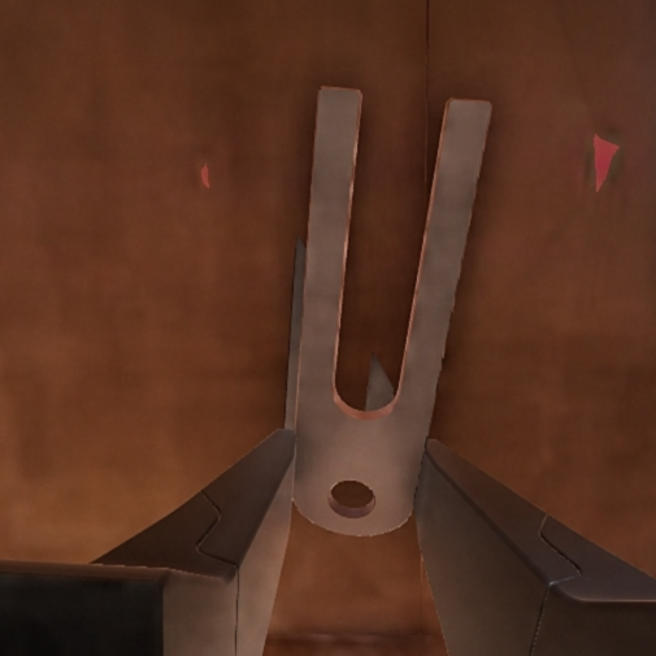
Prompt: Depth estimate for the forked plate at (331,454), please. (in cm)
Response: 10.2

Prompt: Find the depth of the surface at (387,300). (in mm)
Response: 114

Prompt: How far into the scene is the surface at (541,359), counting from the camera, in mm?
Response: 121

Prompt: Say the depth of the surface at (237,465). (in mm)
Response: 84

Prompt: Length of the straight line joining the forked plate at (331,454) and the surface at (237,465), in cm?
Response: 2.4

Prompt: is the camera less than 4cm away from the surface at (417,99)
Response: no

